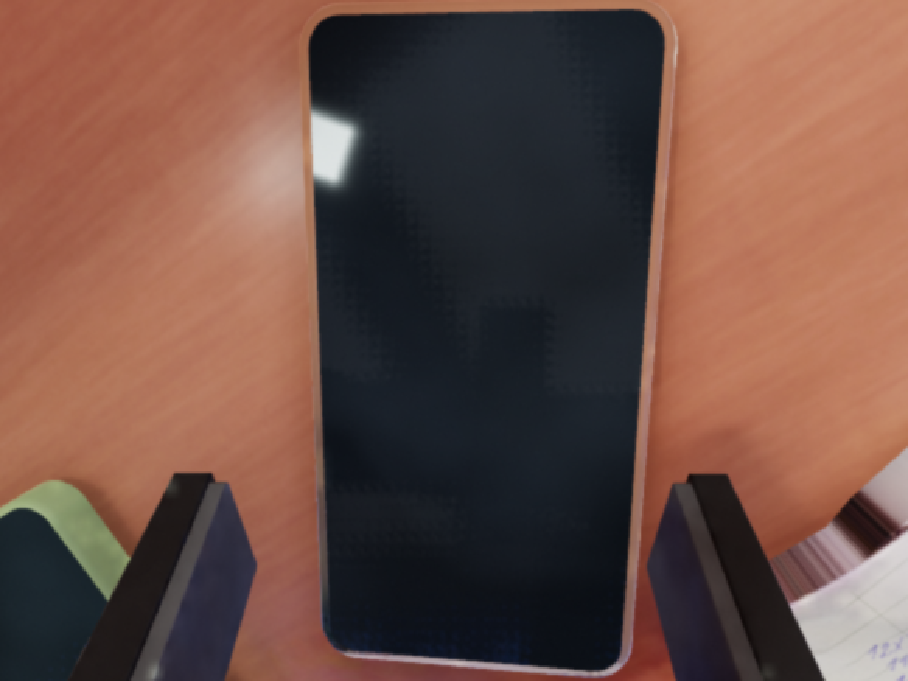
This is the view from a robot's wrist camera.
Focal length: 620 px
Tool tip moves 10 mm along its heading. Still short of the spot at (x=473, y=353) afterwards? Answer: yes
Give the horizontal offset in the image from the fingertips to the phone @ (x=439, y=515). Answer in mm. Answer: left: 3 mm
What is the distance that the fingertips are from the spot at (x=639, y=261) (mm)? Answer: approx. 64 mm
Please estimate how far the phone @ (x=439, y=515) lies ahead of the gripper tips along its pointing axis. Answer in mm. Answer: approx. 17 mm
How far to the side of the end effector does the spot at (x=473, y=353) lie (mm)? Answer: right: 5 mm
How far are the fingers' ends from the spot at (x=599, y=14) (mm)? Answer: approx. 101 mm
